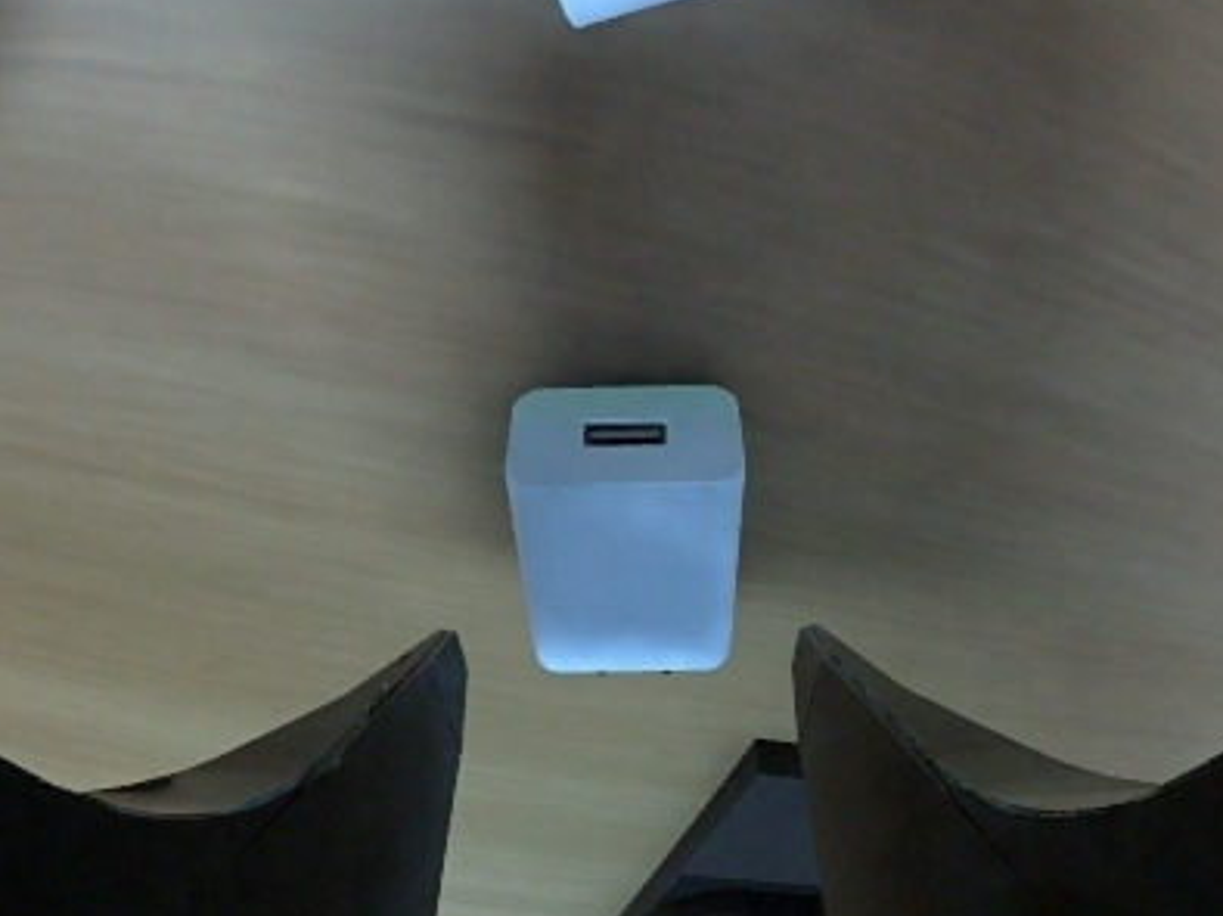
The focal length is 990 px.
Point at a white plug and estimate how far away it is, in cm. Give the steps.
Pixel: (650, 473)
Edges: (516, 529), (738, 529)
Size in pixels = 738 - 516 = 222 px
Actual size ≈ 3.4 cm
Depth = focal length * actual size / size in pixels = 990 * 3.4 / 222 = 15.2 cm
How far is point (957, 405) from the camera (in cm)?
16.2
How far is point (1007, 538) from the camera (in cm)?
18.8
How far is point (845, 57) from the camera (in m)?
0.117
